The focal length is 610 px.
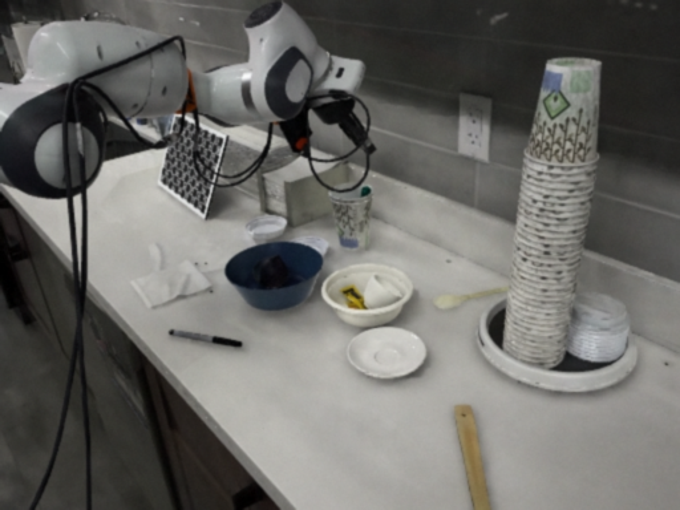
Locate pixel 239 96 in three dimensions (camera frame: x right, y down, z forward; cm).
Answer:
(-15.4, -24.4, 93.1)

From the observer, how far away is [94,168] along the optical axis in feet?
2.12

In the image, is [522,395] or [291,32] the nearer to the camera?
[522,395]

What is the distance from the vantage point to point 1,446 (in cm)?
200.0

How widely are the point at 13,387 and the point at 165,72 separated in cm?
197.1

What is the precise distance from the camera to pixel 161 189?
1627 mm

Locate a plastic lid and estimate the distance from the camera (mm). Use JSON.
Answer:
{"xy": [602, 314], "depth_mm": 868}

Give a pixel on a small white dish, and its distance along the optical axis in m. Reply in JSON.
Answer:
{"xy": [396, 347], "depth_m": 0.954}

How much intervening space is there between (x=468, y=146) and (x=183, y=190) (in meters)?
0.75

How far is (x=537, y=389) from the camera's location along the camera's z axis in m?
0.86

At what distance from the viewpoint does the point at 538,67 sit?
3.125 ft

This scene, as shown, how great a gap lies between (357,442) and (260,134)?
0.98 metres

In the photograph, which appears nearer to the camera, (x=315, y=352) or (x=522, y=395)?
(x=522, y=395)

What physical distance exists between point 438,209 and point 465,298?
22.1cm

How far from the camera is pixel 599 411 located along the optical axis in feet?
2.68

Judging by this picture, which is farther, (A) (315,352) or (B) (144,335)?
(B) (144,335)

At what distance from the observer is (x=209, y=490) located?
115.5 centimetres

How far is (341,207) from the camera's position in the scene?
120.3 cm

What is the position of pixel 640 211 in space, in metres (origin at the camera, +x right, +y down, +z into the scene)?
(0.448, -0.064, 0.903)
